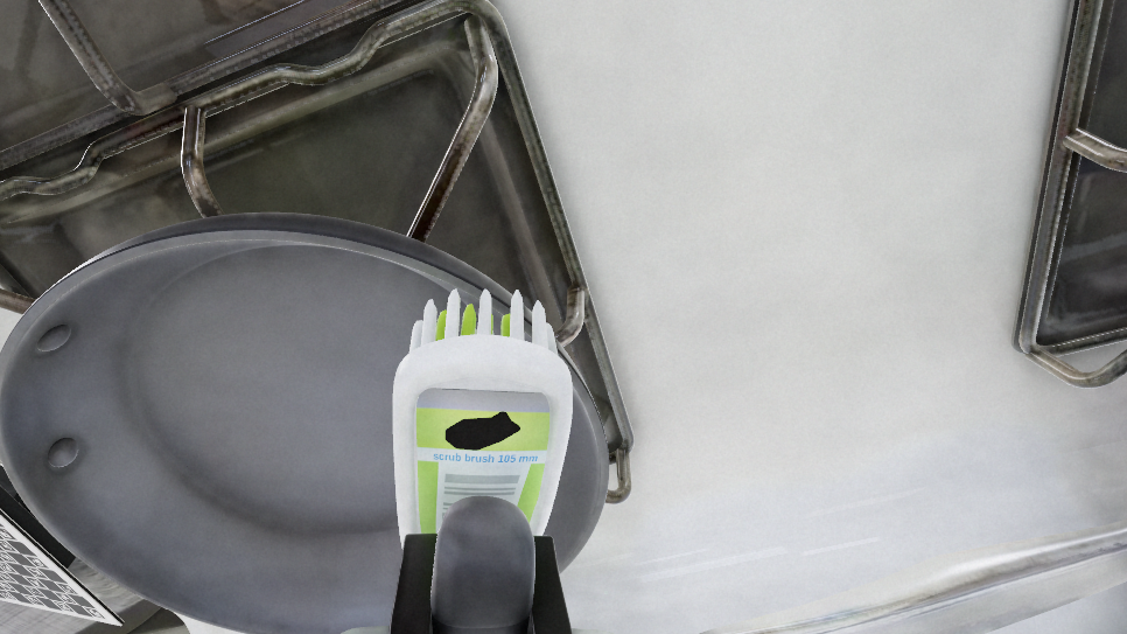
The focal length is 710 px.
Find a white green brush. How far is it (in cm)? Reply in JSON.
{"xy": [492, 483], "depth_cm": 16.3}
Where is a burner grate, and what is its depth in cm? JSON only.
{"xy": [499, 33], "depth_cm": 22.5}
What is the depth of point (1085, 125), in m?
0.250
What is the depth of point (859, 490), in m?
0.367
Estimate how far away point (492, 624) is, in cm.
13.0
